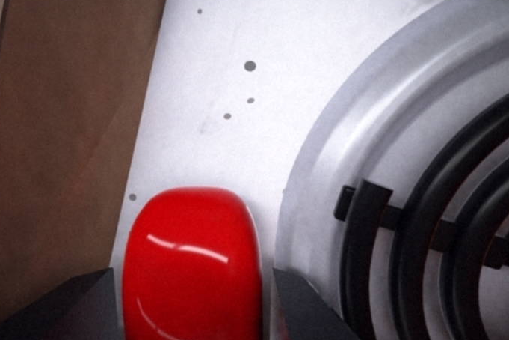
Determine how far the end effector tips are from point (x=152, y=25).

7.2cm

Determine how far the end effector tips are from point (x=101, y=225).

3.4cm

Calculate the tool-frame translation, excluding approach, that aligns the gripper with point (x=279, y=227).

right by 2.2cm and up by 1.9cm

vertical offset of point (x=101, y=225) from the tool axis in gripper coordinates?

up by 1.9cm

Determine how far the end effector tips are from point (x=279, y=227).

3.0cm

